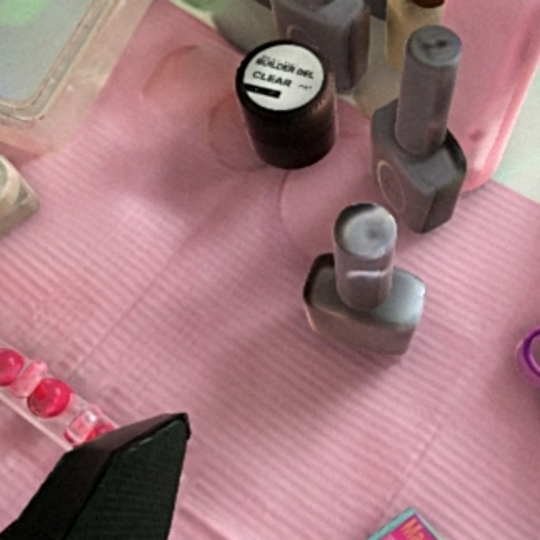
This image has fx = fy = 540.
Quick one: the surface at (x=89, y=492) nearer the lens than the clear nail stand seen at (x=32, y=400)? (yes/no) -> Yes
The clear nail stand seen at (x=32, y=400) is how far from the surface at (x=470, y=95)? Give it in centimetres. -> About 17.5 cm.
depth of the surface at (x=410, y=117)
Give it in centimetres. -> 16.7 cm.
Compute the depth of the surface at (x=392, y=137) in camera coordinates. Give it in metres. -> I'd estimate 0.184 m.
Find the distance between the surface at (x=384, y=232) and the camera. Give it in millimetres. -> That's 132 mm.
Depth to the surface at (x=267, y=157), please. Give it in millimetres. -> Depth: 225 mm.
